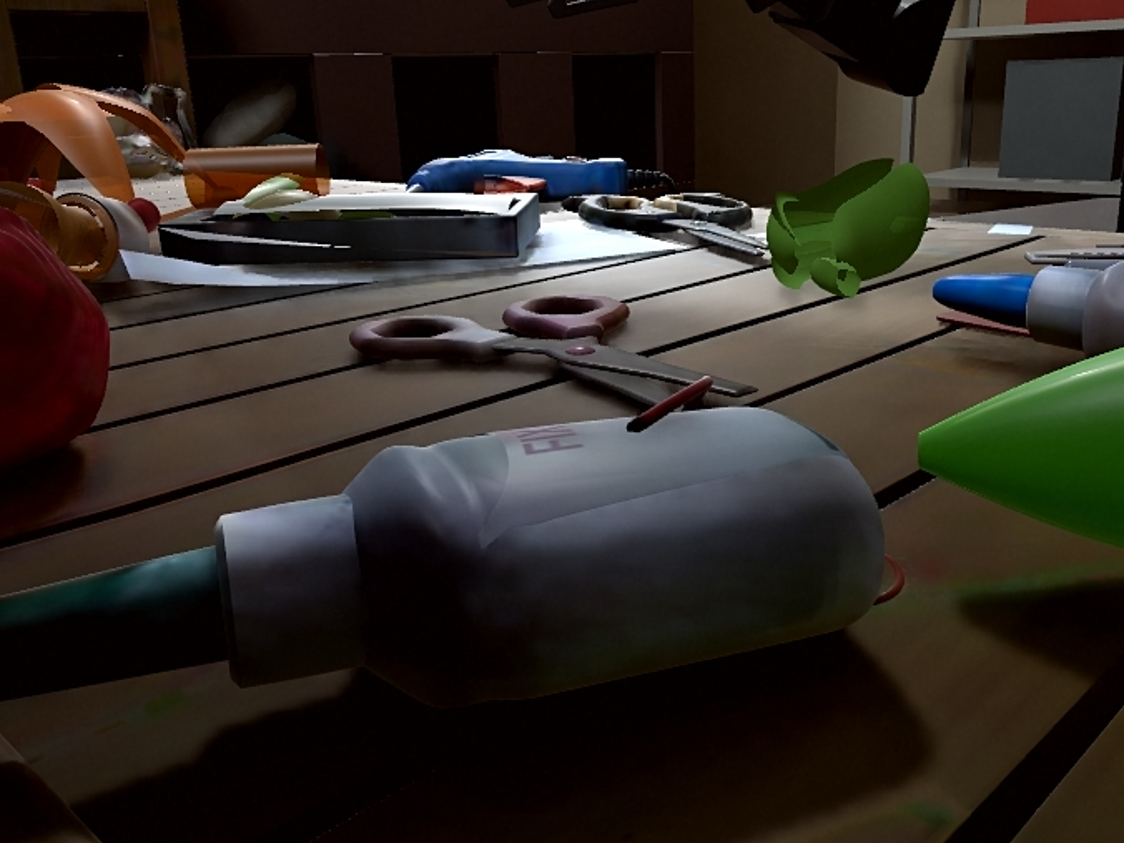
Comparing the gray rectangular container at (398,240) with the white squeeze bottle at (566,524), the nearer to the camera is the white squeeze bottle.
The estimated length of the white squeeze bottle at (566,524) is 6.0 cm.
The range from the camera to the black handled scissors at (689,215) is 51.7 cm.
